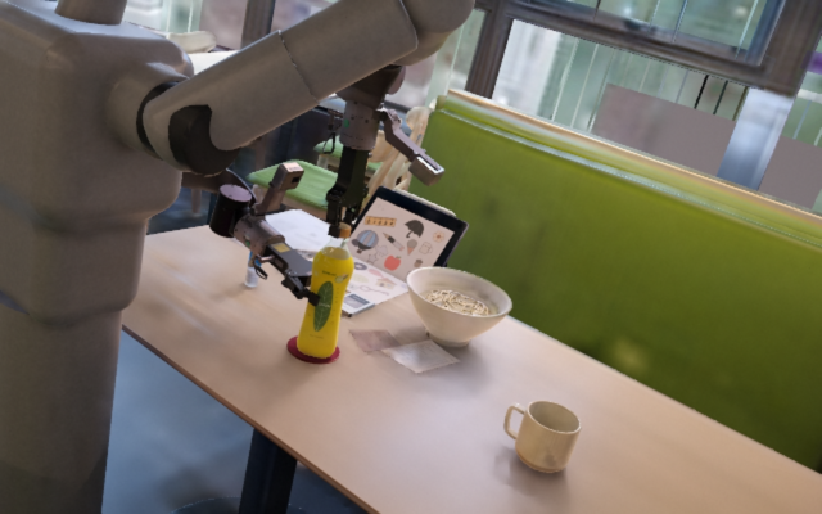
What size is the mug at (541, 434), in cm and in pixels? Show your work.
Actual size: about 11.3 cm
Endpoints: (504, 421), (575, 446)
Size in the image = sqrt((575 - 504)^2 + (446 - 421)^2) = 75 px
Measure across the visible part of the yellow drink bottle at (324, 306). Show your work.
Actual size: about 21.0 cm
Endpoints: (314, 357), (338, 238)
Size in the image = sqrt((338 - 314)^2 + (357 - 238)^2) = 121 px
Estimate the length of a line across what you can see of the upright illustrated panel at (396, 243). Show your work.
Actual size: about 15.1 cm
Endpoints: (383, 270), (412, 213)
Size in the image = sqrt((412 - 383)^2 + (270 - 213)^2) = 64 px
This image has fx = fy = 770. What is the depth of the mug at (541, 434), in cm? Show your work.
Distance from the camera = focal length * actual size / size in the image = 770 * 11.3 / 75 = 116.0 cm
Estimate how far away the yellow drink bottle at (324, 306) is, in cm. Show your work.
Distance from the camera = focal length * actual size / size in the image = 770 * 21.0 / 121 = 133.6 cm
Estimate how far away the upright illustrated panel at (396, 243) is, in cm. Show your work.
Distance from the camera = focal length * actual size / size in the image = 770 * 15.1 / 64 = 181.7 cm
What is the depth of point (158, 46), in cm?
90.6
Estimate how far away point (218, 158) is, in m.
0.831
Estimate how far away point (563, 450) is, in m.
1.126
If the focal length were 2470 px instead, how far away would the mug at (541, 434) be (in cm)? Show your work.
Distance from the camera = focal length * actual size / size in the image = 2470 * 11.3 / 75 = 372.1 cm
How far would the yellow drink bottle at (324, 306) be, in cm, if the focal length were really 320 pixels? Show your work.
Distance from the camera = focal length * actual size / size in the image = 320 * 21.0 / 121 = 55.5 cm
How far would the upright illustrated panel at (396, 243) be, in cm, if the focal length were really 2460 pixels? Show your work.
Distance from the camera = focal length * actual size / size in the image = 2460 * 15.1 / 64 = 580.4 cm
